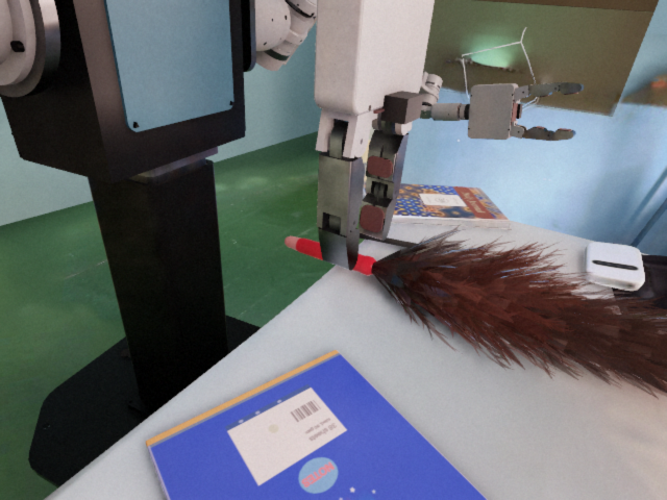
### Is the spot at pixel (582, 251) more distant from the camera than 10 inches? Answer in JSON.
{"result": true}

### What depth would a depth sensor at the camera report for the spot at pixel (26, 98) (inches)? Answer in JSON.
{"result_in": 19.2}

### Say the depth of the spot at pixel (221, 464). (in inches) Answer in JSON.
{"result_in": 10.5}

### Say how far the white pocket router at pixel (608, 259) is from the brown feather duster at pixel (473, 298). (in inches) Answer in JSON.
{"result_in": 10.5}

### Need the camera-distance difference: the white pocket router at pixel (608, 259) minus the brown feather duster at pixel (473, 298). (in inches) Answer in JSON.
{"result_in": 5.5}

